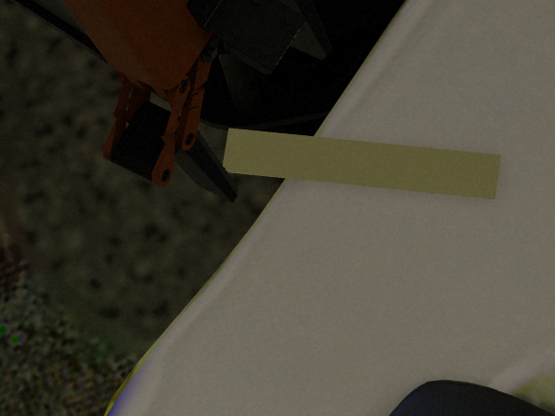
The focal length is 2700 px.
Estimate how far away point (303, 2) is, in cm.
120.6
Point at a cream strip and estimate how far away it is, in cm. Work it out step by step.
Location: (352, 165)
Edge pixels: (224, 149), (497, 177)
Apparent span = sqrt((497 - 224)^2 + (177 - 149)^2) = 274 px
Physical span ≈ 14.6 cm
Distance from the camera = focal length * physical span / apparent span = 2700 * 14.6 / 274 = 143.9 cm
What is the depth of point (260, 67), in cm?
113.4
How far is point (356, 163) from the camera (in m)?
1.434
